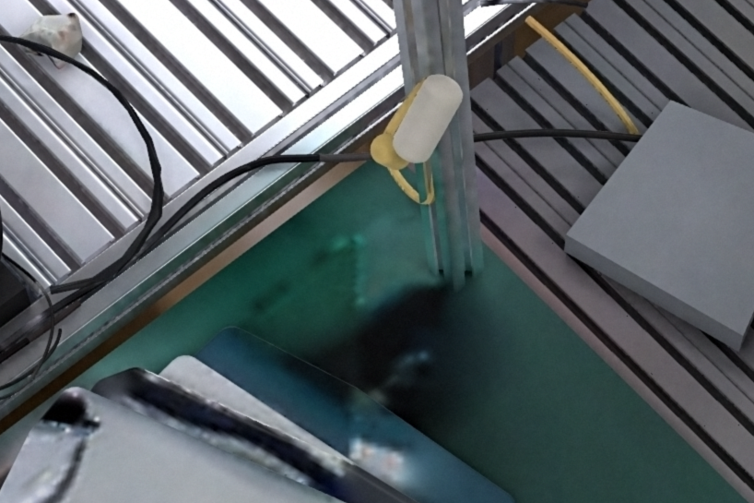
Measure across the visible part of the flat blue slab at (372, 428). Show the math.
Real size ≈ 4.7 cm
Edges: (352, 461), (386, 408)
Apparent size = √((386 − 352)² + (461 − 408)²) = 63 px
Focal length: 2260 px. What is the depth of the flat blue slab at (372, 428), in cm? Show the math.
Distance = focal length × real size ÷ apparent size = 2260 × 4.7 ÷ 63 = 168.6 cm
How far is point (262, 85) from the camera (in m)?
1.695
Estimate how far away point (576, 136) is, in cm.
168.0
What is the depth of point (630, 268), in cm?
163.2
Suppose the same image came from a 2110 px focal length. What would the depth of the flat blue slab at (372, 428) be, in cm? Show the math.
Distance = focal length × real size ÷ apparent size = 2110 × 4.7 ÷ 63 = 157.4 cm
